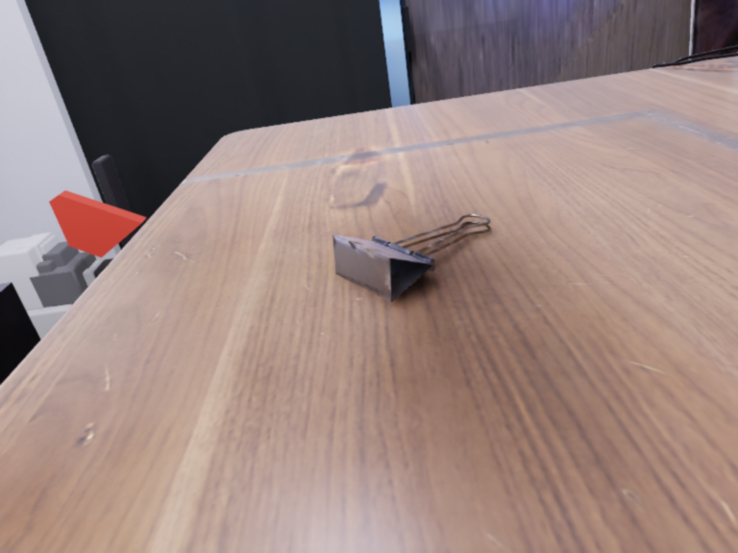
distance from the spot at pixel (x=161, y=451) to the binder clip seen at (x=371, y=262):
0.133 m
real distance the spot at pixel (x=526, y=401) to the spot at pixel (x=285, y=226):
0.243 m
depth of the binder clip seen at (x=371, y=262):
0.284 m
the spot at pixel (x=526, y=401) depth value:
0.202 m
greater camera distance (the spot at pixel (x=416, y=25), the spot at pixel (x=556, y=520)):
the spot at pixel (x=416, y=25)
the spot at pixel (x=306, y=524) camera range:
0.168 m
